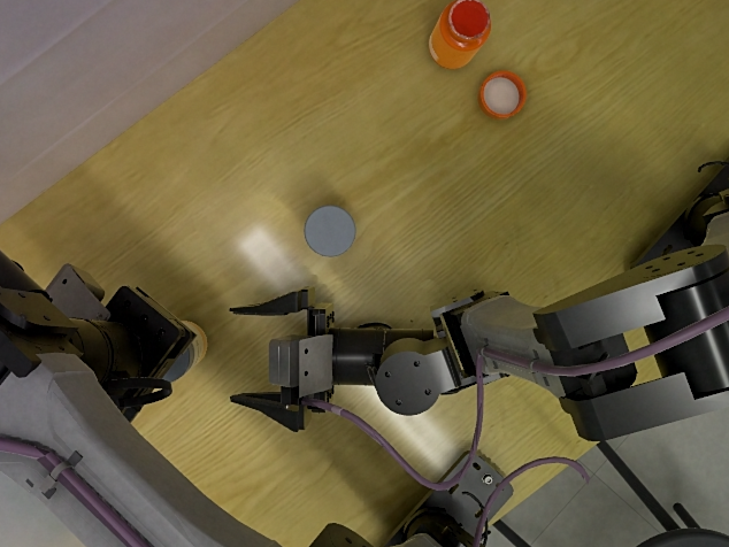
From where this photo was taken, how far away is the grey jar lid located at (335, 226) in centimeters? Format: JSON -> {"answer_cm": 66.3}
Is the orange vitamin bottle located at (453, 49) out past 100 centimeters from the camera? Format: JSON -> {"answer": false}
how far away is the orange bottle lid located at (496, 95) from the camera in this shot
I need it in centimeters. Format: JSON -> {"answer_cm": 76.0}
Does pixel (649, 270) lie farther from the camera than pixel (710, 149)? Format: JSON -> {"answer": false}
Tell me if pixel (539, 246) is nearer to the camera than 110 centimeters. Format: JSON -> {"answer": true}
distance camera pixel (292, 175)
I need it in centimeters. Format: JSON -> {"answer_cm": 75.4}
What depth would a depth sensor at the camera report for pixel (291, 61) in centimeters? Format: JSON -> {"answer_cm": 74.8}
